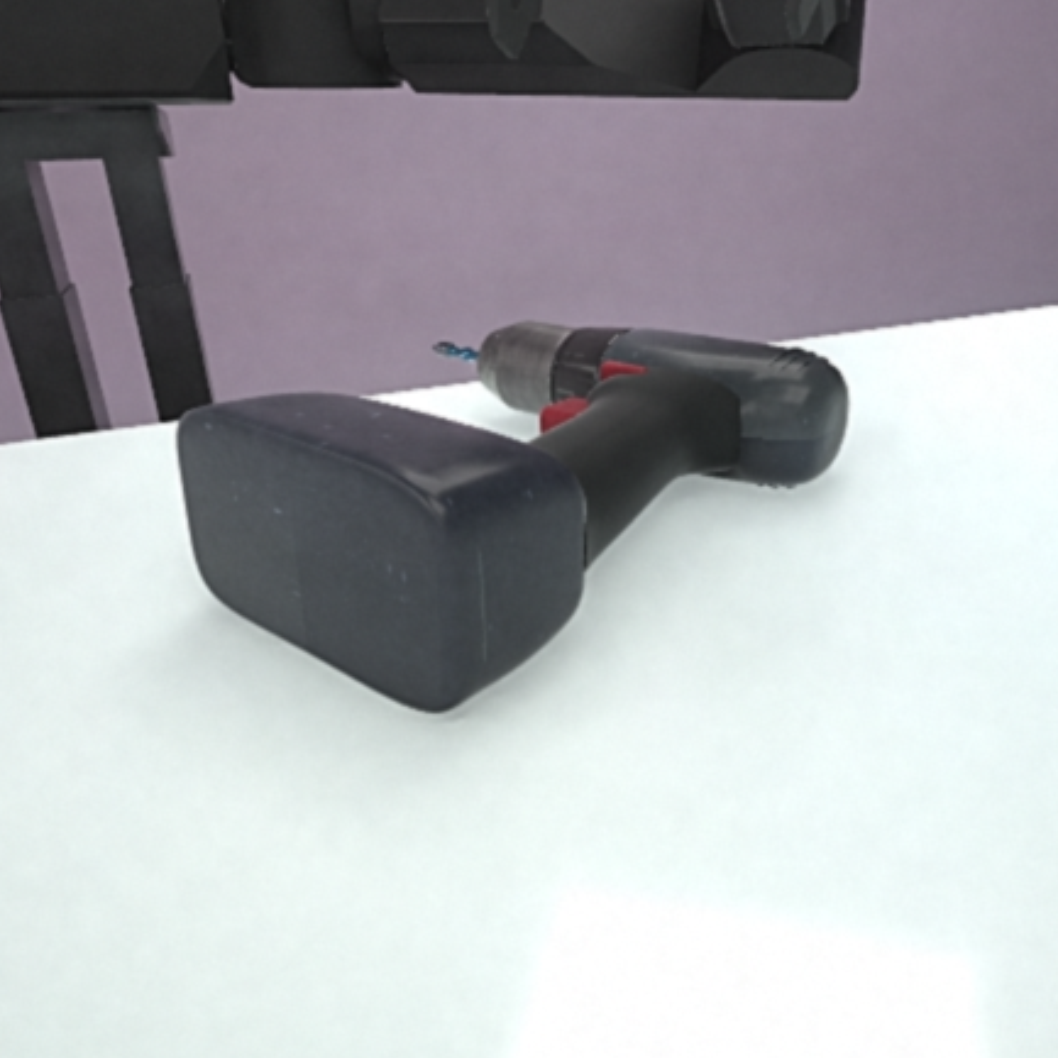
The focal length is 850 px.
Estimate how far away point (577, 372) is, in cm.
34.4
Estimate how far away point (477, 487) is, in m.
0.18
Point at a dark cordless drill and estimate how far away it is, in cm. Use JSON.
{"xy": [350, 563], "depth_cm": 19.5}
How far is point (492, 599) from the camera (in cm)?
18.8
